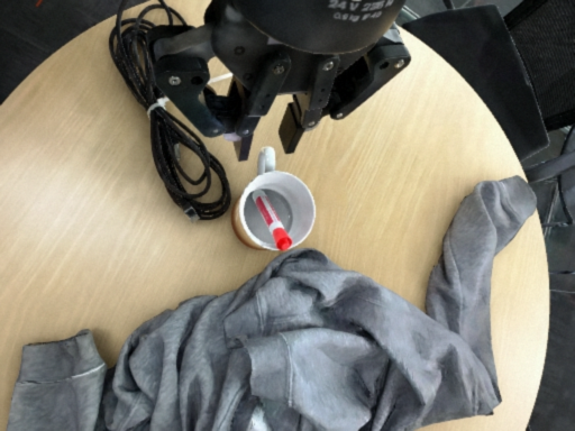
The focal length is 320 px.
straight-line distance the surface at (28,157) to the black coiled cable @ (163,146) (meters): 0.159
d_depth(the surface at (364,372), the surface at (389,16)) (meters): 0.328
straight-line distance the surface at (404,335) to the surface at (432,45) (meters): 0.814
depth to the surface at (274,27) (meters): 0.113
measured depth of the black coiled cable @ (163,146) (meters): 0.418
the surface at (404,335) distance from viewpoint (meters): 0.432
viewer distance to the surface at (485,303) (meters): 0.542
